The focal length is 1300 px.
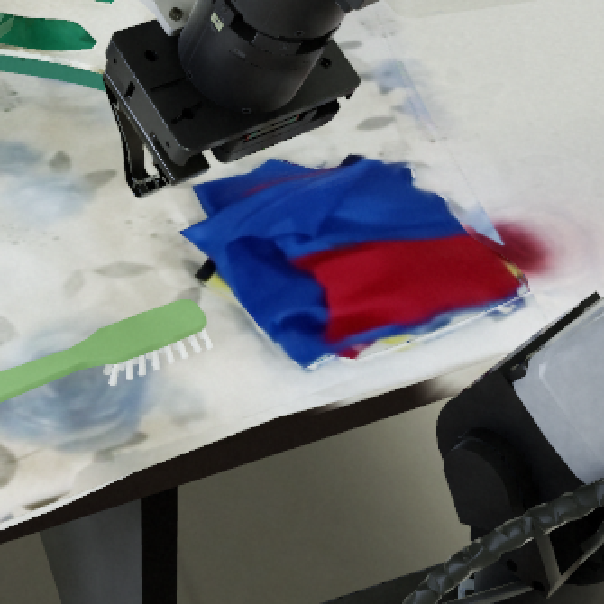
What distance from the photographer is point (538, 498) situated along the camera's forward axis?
50.2cm

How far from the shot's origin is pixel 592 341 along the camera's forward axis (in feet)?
1.485

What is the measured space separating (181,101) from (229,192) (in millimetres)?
271

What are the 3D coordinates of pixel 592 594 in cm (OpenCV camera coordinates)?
(11.8, 11.9, 53.3)

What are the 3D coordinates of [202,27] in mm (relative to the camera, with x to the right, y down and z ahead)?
(-41, -113, 532)

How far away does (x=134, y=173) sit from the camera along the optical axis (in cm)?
62.7

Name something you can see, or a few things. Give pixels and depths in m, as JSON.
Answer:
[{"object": "green brush", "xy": [128, 343], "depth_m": 0.699}]

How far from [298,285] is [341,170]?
0.442 feet

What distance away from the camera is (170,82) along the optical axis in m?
0.552

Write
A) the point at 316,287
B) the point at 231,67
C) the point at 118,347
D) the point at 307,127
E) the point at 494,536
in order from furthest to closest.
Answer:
1. the point at 316,287
2. the point at 118,347
3. the point at 307,127
4. the point at 231,67
5. the point at 494,536

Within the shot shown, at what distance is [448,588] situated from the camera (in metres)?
0.481

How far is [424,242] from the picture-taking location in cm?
79.0

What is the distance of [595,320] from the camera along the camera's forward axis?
455 mm

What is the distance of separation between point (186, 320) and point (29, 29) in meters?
0.180

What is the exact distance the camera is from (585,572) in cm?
53.2

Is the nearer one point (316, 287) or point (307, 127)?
point (307, 127)

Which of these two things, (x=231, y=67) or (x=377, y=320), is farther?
(x=377, y=320)

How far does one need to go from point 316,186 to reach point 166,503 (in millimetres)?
228
